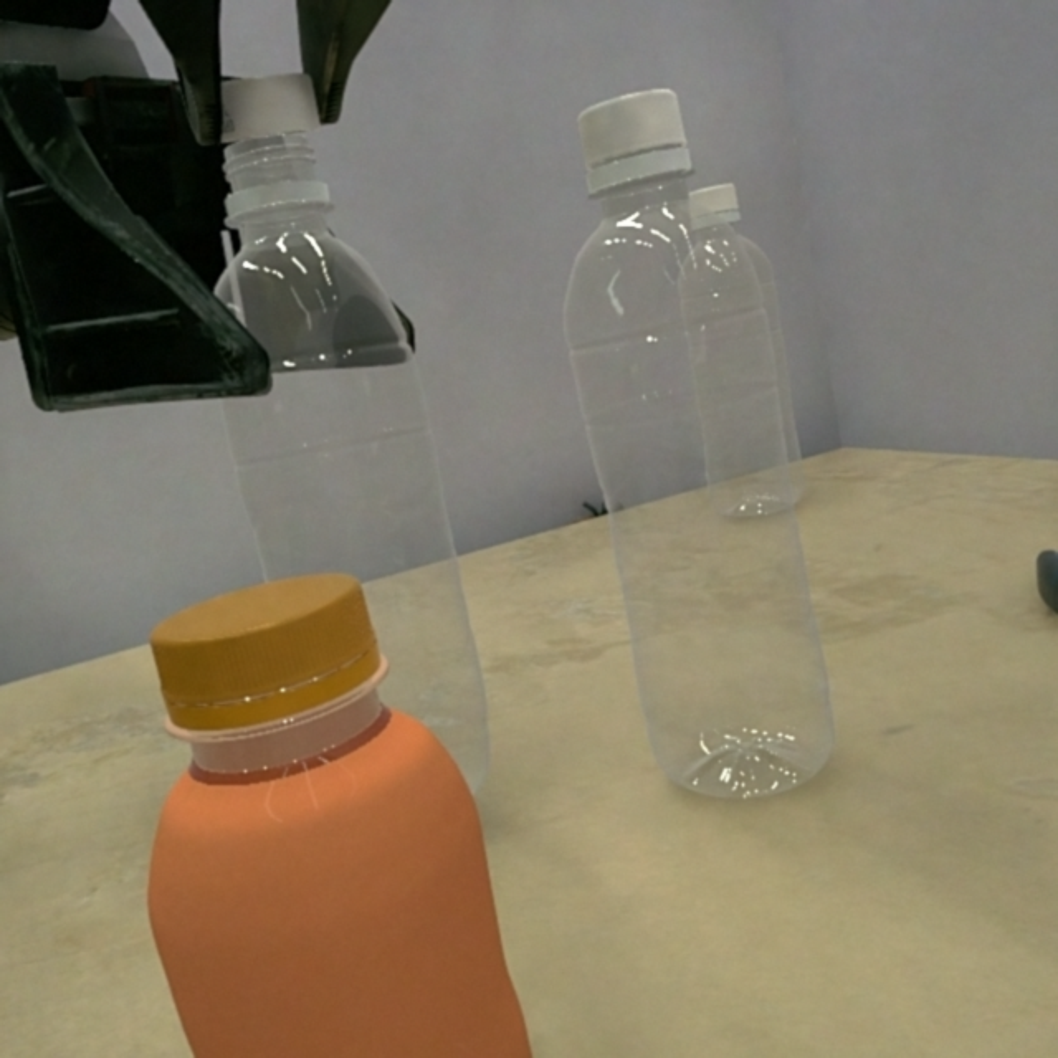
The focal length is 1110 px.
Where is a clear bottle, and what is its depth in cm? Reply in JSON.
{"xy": [741, 597], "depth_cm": 32.3}
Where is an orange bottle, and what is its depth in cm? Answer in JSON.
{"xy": [313, 797], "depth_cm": 19.0}
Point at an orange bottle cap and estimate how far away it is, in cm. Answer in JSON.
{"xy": [290, 627], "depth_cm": 18.9}
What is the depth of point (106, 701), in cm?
61.3
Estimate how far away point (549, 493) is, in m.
0.86
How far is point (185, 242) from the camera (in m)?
0.39
